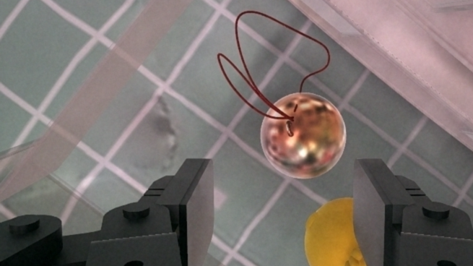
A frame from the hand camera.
How far is it from the fingertips to the shiny round bell near (307, 142)? Round it. Spell it out. three centimetres
sideways + vertical offset from gripper axis to the point at (21, 106)
Round it. Spell it out. thirteen centimetres left; zero centimetres up
Give the along-axis distance from the fingertip plane to the point at (21, 106). Round it. Spell it out. twelve centimetres
